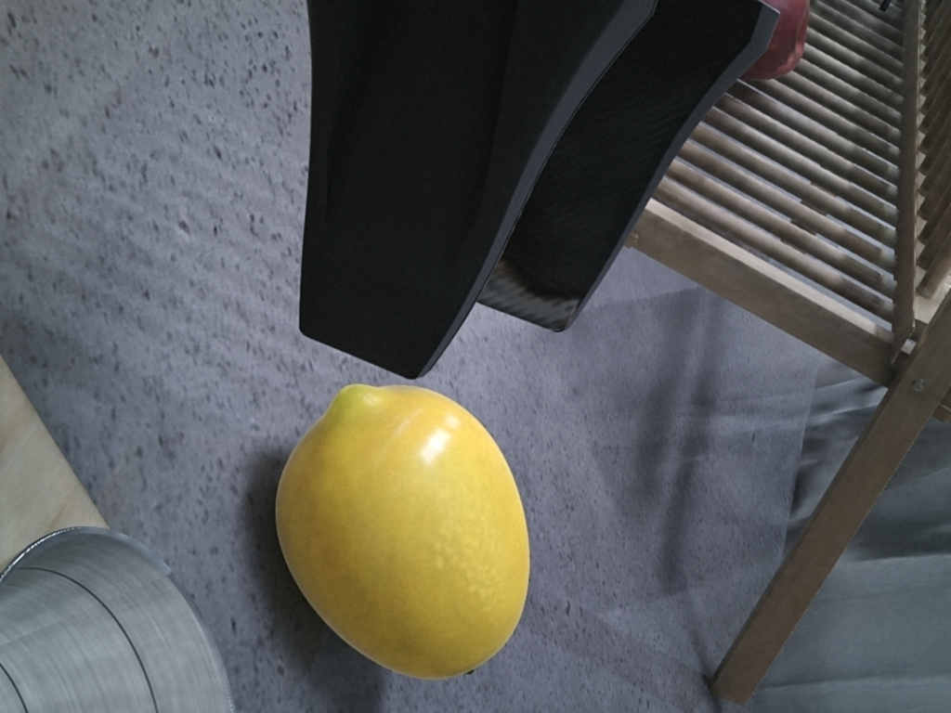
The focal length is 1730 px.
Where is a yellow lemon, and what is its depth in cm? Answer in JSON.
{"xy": [437, 564], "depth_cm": 45.2}
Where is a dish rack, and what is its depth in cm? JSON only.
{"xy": [857, 26], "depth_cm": 94.2}
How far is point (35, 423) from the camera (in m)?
0.356
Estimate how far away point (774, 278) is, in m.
0.693
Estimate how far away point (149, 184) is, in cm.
45.4
